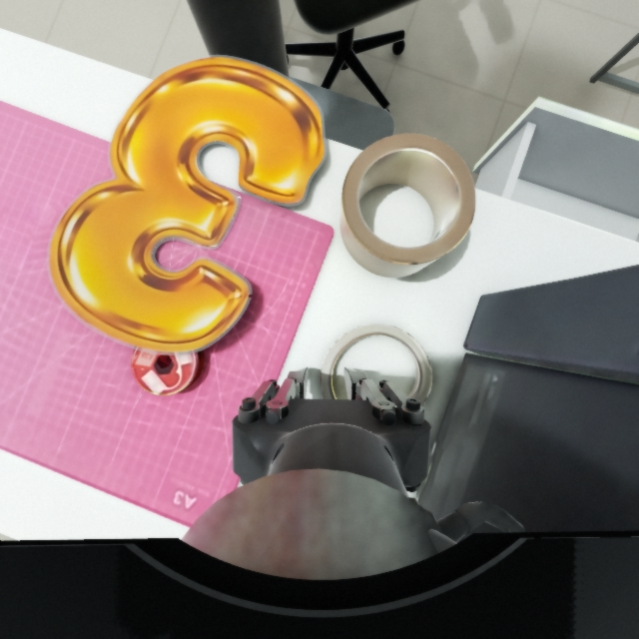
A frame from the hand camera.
Depth to the brown packing tape roll at [421, 152], please. Roughly is fine.
~8 inches
What's the camera's distance to the narrow tape roll at [334, 350]? Roughly is fine.
~9 inches
Checking: how far is the office chair at [353, 16] from my camera right now? Roughly is fine.
~24 inches
Quick one: pixel [592, 439] nearer the lens than pixel [15, 159]? True or false?
true
